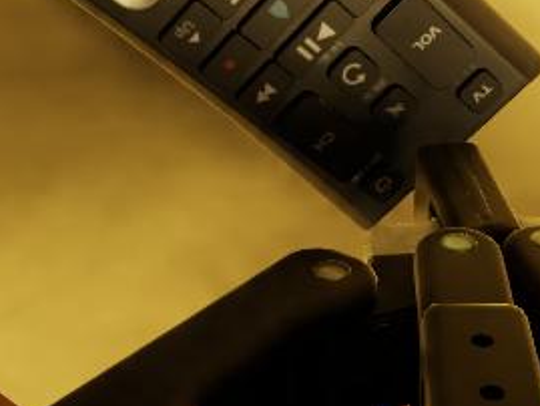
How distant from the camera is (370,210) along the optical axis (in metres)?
0.19

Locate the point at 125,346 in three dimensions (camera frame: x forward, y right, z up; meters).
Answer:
(0.235, -0.036, -0.037)

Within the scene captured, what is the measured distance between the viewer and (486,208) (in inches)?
5.40

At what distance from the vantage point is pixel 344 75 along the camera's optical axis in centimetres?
16.9

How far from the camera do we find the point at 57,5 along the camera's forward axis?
17.9 centimetres

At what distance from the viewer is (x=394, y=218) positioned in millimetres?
229

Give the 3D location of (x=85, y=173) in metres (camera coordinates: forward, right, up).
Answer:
(0.203, -0.040, 0.006)

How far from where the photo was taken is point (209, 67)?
16.2 cm

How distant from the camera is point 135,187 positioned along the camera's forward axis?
0.681 feet

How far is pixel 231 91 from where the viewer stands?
16.8 cm

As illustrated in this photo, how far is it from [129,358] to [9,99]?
0.10m

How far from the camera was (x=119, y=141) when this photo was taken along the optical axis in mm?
200

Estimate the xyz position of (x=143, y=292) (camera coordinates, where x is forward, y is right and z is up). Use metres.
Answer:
(0.226, -0.031, -0.022)
